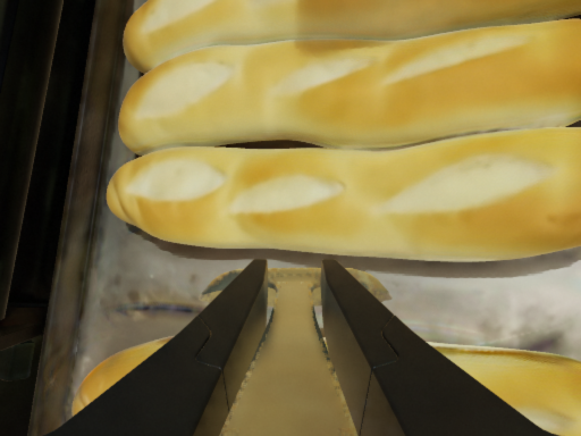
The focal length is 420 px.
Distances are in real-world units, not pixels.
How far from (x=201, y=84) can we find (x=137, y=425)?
0.296 m

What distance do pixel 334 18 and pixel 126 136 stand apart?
0.637ft

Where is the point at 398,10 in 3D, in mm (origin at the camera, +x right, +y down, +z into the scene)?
(72, -137, 279)

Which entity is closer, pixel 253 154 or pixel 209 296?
pixel 209 296

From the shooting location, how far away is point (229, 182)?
0.295 meters

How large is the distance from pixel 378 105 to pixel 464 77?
0.163ft

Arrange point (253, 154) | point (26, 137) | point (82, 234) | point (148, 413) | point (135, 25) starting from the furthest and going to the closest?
point (82, 234) > point (135, 25) > point (26, 137) > point (253, 154) > point (148, 413)

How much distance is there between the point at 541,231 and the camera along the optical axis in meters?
0.213

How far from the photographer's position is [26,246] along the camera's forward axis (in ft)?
1.332

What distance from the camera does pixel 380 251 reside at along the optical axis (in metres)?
0.263

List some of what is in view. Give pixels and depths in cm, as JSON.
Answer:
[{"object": "golden baguette", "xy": [335, 209], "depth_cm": 26.1}]

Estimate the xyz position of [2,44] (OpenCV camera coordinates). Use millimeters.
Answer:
(-189, -113, 276)

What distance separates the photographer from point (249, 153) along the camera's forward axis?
0.302 meters

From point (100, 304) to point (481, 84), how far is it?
0.355 meters

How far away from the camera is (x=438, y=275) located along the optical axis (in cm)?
28.5

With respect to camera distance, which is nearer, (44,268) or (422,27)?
(422,27)

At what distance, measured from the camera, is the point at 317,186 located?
26.7cm

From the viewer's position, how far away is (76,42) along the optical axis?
1.456 feet
